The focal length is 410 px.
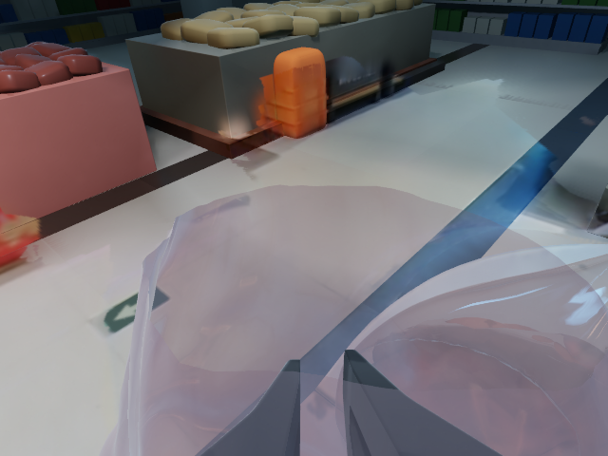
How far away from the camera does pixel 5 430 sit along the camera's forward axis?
4.282 ft

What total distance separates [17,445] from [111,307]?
590mm

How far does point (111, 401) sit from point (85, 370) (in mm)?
197

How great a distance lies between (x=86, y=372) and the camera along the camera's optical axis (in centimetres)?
147.5

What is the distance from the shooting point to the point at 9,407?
1.374 metres

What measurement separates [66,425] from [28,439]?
4.40 inches

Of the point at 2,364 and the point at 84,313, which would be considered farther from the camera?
the point at 84,313

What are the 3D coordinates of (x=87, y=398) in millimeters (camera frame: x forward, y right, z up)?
(1389, -738, -582)

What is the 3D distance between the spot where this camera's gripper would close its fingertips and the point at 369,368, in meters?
0.024

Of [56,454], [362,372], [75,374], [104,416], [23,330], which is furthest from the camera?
[23,330]

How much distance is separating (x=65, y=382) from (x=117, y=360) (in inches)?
6.99

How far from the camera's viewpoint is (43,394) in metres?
1.408

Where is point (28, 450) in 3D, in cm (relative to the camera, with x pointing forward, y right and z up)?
(124.9, -84.4, -68.4)

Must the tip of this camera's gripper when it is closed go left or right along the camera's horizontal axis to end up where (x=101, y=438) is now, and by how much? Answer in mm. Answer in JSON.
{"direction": "left", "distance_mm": 639}

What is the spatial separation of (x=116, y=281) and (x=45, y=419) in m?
0.670

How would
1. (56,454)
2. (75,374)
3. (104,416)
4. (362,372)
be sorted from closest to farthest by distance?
(362,372) → (56,454) → (104,416) → (75,374)

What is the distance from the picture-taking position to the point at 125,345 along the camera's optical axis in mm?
1572

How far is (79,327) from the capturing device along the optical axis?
166.0cm

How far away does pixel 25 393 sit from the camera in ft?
4.640

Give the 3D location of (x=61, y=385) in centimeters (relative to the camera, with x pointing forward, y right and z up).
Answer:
(143.7, -85.7, -55.5)

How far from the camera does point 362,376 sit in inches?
3.25

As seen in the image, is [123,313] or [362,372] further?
[123,313]

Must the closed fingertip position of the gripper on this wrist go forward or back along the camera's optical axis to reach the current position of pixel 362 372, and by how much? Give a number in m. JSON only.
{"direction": "back", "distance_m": 0.023}

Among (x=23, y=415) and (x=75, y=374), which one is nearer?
(x=23, y=415)

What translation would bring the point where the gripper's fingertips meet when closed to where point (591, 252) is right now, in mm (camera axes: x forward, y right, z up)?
(567, 472, -1)

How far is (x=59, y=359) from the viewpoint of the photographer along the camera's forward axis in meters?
1.530

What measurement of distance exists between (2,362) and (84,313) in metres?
0.313
